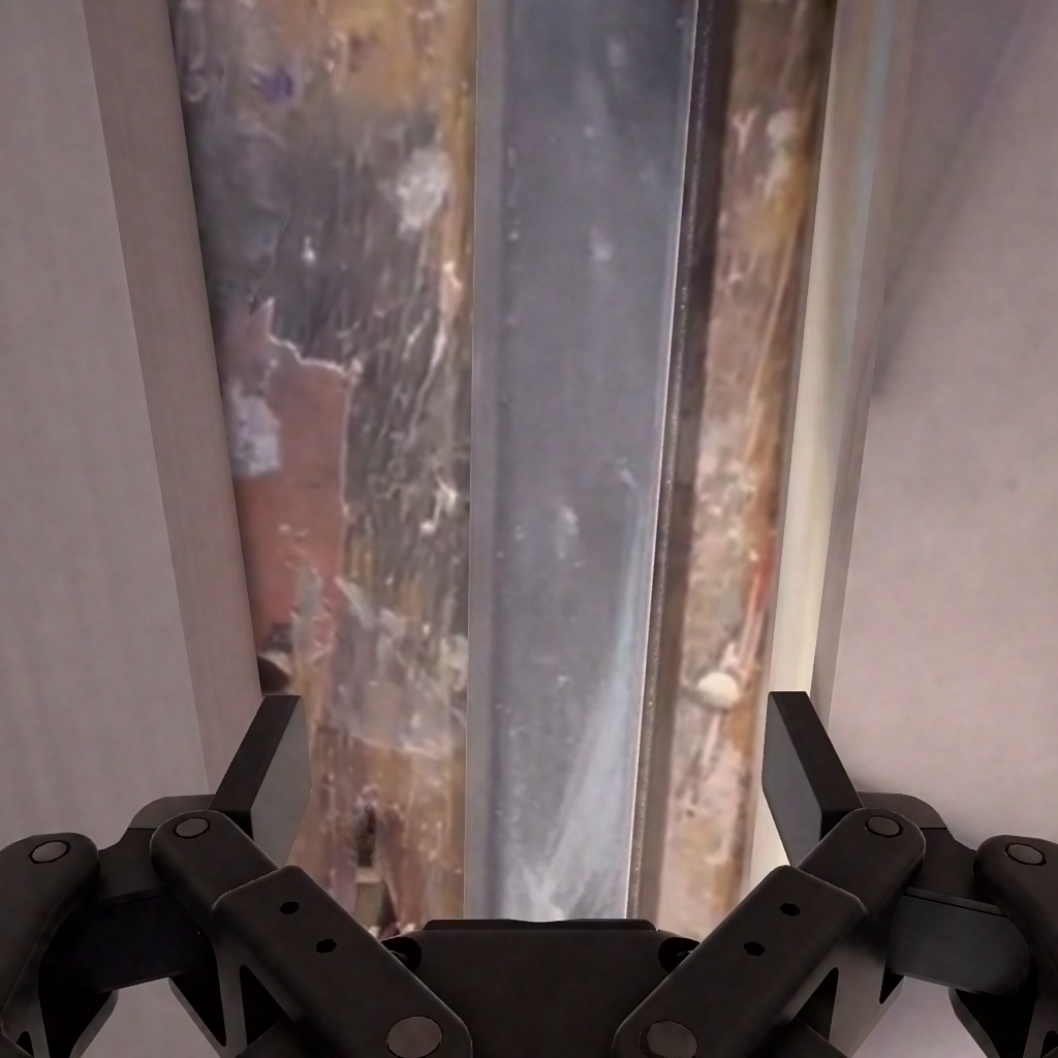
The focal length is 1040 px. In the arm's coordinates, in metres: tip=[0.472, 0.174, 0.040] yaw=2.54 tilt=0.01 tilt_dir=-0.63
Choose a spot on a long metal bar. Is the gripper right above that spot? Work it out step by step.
Long metal bar: pixel (555, 276)
Where the gripper would land: (536, 577)
Offset right in the image ≈ 0.004 m
Offset up in the image ≈ 0.077 m
Image right, in the arm's axes = (cos(yaw), sin(yaw)) = (cos(2.54), sin(2.54)) = (-0.824, 0.566)
Image up, in the arm's axes = (-sin(yaw), cos(yaw)) = (-0.566, -0.824)
Move = offset right * image right + offset up * image up = 0.004 * (-0.824, 0.566) + 0.077 * (-0.566, -0.824) = (-0.047, -0.061) m
New position = tip + move = (0.472, 0.174) + (-0.047, -0.061) = (0.425, 0.113) m
Length of the move = sqrt((-0.047)^2 + (-0.061)^2) = 0.077 m
Lined up (within 0.02 m)? 0.077 >= 0.02, so no
